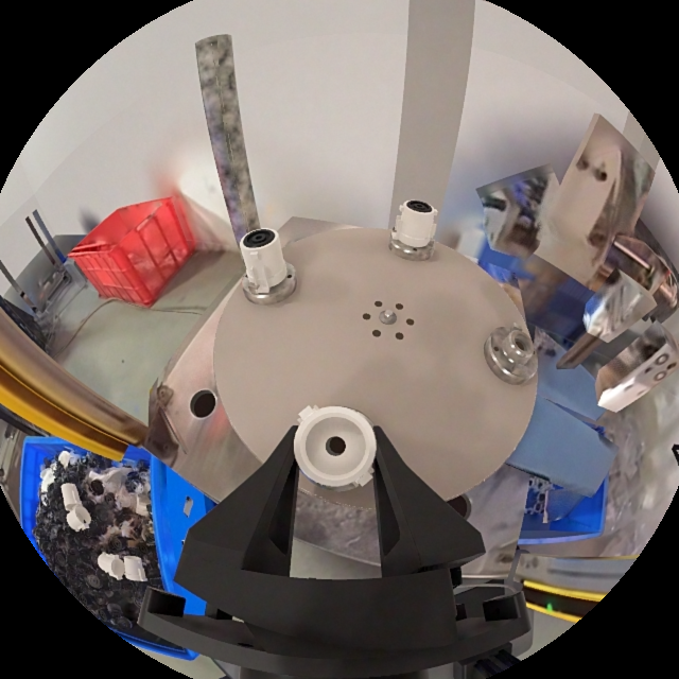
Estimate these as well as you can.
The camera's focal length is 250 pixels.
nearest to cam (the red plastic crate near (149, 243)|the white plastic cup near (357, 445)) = white plastic cup
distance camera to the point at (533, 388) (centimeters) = 17.7
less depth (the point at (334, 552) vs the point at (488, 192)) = point at (488, 192)
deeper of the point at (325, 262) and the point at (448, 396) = point at (325, 262)
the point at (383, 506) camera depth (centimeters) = 9.5
